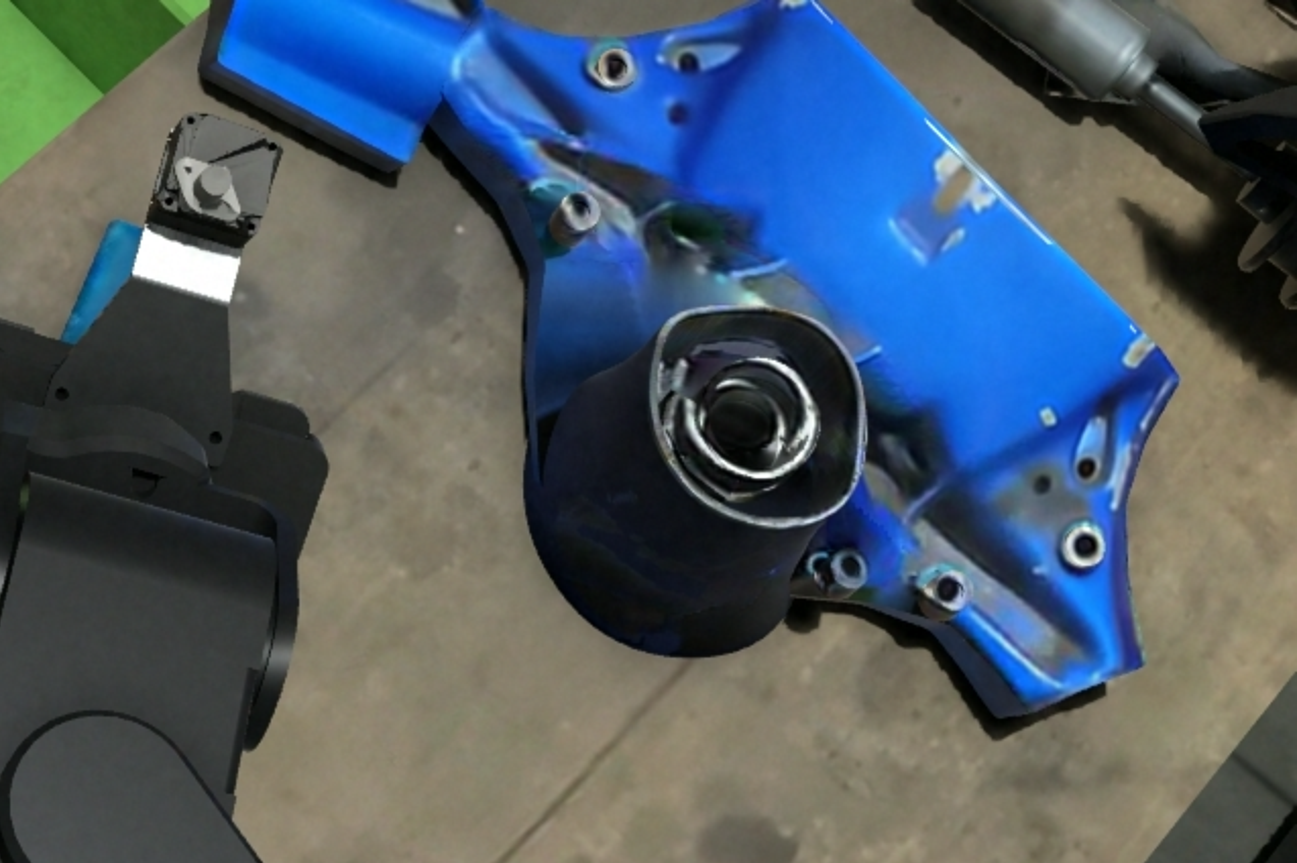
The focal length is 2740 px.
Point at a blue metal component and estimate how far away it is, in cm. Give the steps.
Position in the image: (933, 418)
Opposite edges: (523, 484), (915, 99)
Apparent size = √((915 − 523)² + (484 − 99)²) = 549 px
True size ≈ 17.0 cm
Distance from the camera = focal length × true size / apparent size = 2740 × 17.0 / 549 = 84.8 cm
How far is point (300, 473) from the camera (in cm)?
70.1
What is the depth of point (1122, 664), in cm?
84.1
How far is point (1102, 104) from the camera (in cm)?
94.0
